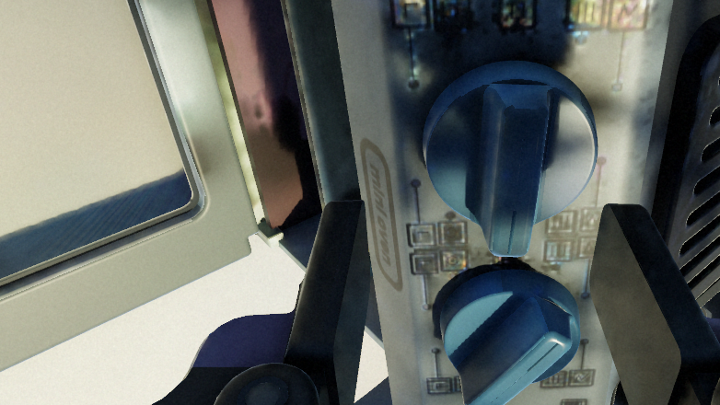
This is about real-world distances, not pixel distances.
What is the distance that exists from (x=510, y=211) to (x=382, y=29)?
1.90 inches

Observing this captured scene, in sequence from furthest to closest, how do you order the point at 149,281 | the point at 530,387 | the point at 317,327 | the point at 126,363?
1. the point at 126,363
2. the point at 149,281
3. the point at 530,387
4. the point at 317,327

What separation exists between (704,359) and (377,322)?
1.031ft

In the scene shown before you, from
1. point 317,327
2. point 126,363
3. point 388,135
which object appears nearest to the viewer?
point 317,327

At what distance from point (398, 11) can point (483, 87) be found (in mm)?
24

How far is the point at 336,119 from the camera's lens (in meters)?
0.339

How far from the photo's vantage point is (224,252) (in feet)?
1.486

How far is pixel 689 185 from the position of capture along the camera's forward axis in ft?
0.461

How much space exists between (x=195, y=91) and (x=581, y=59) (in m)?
0.317

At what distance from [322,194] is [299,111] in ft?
0.355

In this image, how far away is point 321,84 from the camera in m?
0.324

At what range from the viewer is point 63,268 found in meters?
0.396

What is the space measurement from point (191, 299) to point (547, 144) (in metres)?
0.451

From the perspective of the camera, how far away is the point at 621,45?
4.48 inches

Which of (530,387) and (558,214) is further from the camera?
(530,387)

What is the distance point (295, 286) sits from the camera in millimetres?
579

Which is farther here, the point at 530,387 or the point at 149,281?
the point at 149,281

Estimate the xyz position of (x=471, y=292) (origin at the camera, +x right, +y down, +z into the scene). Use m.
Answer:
(0.031, 0.025, 0.152)

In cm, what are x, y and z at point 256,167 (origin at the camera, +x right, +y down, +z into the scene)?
(-7.7, -2.7, 44.0)

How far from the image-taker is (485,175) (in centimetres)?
12.3

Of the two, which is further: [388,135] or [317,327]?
[388,135]

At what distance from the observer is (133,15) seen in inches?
14.21

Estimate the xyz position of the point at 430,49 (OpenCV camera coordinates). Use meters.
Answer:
(0.016, -0.034, 0.121)
